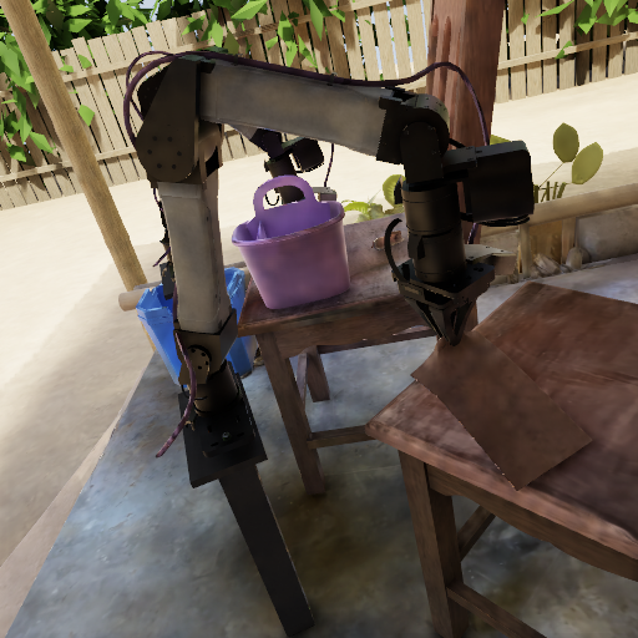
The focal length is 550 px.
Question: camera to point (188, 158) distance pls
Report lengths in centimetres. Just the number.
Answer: 55.6

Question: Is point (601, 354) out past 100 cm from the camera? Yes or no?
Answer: No

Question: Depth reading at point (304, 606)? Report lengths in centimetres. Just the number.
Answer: 100.4

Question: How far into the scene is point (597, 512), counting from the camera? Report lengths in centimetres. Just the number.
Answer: 54.9

